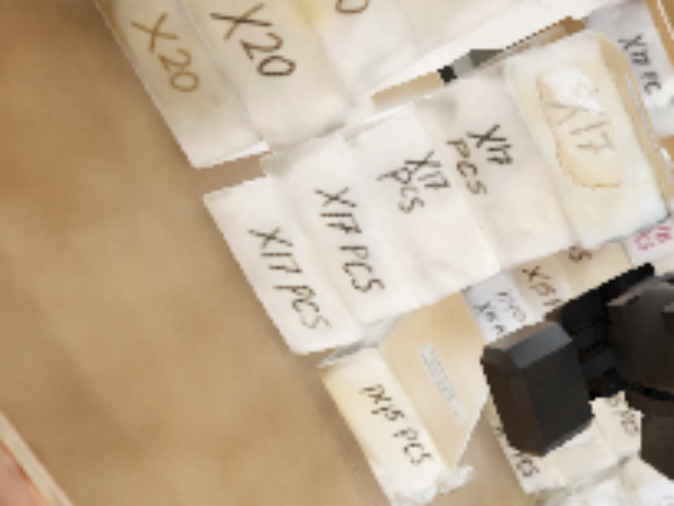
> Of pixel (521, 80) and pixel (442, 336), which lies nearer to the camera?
pixel (521, 80)
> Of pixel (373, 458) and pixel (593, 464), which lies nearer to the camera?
pixel (373, 458)
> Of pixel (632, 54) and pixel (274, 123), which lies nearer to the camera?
pixel (274, 123)
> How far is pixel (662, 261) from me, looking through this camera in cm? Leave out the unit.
56.7
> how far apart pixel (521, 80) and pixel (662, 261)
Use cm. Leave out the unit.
24.5
